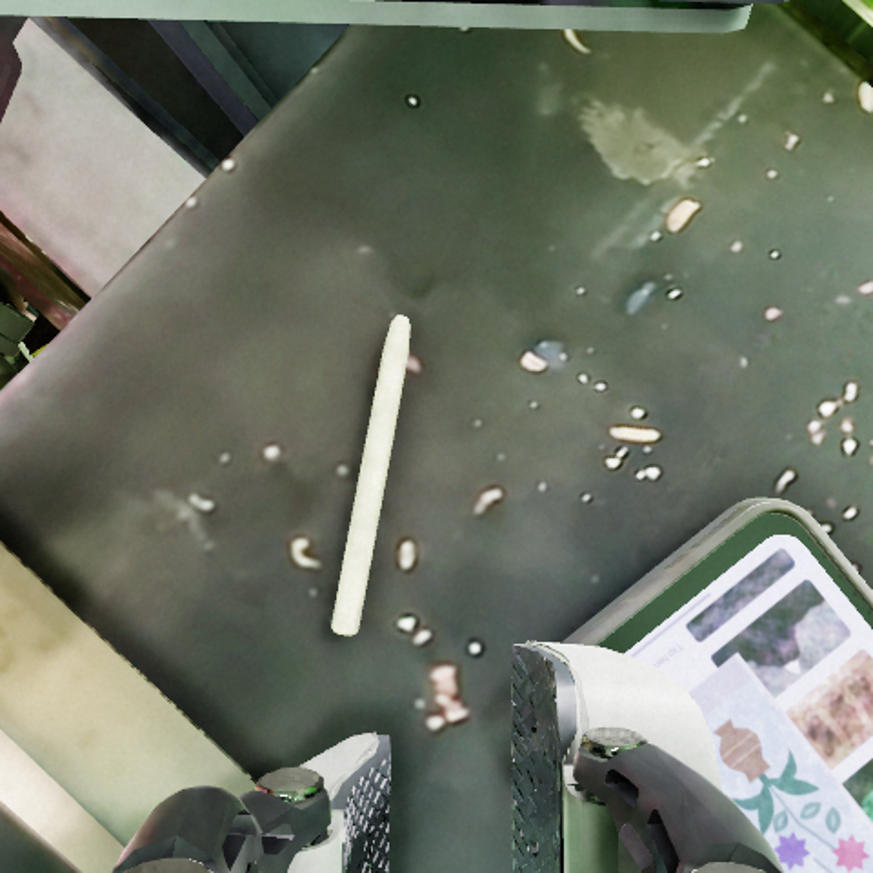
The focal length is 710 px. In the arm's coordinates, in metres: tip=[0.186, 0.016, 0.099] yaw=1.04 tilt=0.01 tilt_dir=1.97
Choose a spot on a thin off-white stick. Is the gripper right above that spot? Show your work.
Thin off-white stick: pixel (390, 408)
Where the gripper would land: (449, 727)
Error right in the image ≈ -0.013 m
Error up in the image ≈ 0.071 m
Image right, in the arm's axes = (cos(yaw), sin(yaw)) = (cos(1.04), sin(1.04)) = (0.506, 0.862)
Image up, in the arm's axes = (-sin(yaw), cos(yaw)) = (-0.862, 0.506)
Move = error right * image right + error up * image up = -0.013 * (0.506, 0.862) + 0.071 * (-0.862, 0.506) = (-0.068, 0.025) m
New position = tip + move = (0.186, 0.016) + (-0.068, 0.025) = (0.118, 0.041) m
Distance to move = sqrt((-0.068)^2 + 0.025^2) = 0.072 m
Lined up (within 0.02 m)? 0.072 >= 0.02, so no
